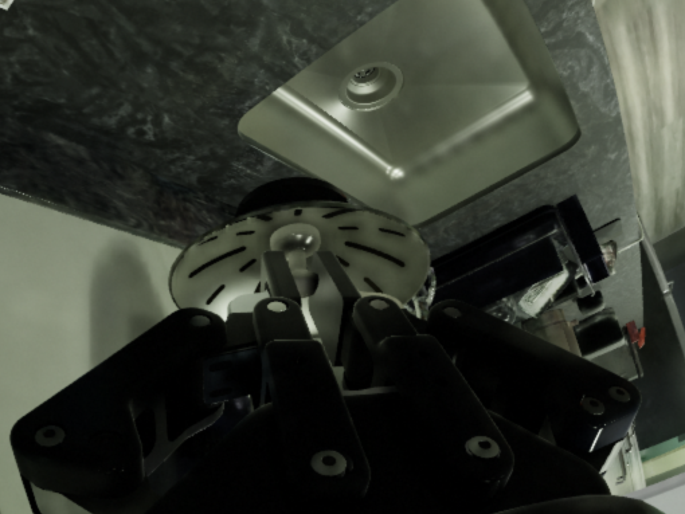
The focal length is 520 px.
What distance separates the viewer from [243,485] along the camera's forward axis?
74 mm

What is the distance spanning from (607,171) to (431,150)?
394 mm

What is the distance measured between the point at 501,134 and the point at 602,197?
35.7 cm

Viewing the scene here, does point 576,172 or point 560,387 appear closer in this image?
point 560,387

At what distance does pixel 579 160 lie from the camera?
94.8 cm

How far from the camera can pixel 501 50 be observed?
2.731 ft

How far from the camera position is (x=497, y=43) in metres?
0.815

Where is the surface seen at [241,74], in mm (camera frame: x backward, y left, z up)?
(-554, 108, 206)

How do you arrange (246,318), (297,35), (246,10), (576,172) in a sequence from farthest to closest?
1. (576,172)
2. (297,35)
3. (246,10)
4. (246,318)

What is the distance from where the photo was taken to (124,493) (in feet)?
0.241

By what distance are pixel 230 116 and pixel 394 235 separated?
49.8cm

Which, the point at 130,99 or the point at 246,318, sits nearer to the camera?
the point at 246,318

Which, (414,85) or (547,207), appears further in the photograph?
(547,207)

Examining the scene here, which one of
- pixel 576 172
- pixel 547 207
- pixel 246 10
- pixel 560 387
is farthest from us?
pixel 547 207

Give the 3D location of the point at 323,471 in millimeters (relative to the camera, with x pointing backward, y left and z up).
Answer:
(-71, 2, -31)

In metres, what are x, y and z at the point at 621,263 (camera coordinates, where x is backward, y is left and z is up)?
(-1.714, -1.015, -0.024)

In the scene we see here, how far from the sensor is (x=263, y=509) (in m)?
0.071

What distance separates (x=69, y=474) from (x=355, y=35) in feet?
2.498

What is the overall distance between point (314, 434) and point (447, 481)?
23 mm

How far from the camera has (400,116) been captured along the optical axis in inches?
37.06

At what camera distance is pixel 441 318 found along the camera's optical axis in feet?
0.422

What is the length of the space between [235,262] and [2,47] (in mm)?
429

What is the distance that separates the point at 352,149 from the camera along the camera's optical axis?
0.967m
